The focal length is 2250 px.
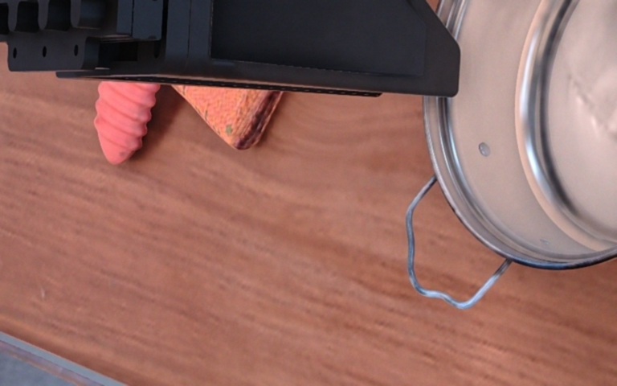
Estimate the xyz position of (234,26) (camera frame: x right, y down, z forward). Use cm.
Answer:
(-1.6, -3.7, 49.7)

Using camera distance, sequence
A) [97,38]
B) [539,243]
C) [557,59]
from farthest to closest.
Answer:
[557,59] > [539,243] > [97,38]

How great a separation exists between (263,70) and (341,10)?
1.33 inches

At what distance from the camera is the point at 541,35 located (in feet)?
1.814

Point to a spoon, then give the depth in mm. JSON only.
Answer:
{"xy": [128, 105], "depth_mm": 661}

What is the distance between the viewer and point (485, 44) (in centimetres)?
54.6

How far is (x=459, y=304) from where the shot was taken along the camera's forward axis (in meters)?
0.525

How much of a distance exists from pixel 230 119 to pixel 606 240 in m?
0.141

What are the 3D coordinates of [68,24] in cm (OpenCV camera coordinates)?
(-5.2, -3.7, 48.9)

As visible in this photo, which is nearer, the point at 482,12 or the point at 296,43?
the point at 296,43

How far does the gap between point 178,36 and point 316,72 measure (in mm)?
40

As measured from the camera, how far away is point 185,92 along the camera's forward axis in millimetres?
648

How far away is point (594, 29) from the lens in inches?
21.38

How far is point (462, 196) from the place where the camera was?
0.528 metres

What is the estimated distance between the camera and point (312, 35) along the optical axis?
50.7cm

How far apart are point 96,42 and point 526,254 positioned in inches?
4.27

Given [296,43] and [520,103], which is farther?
[520,103]

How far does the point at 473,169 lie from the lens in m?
0.534
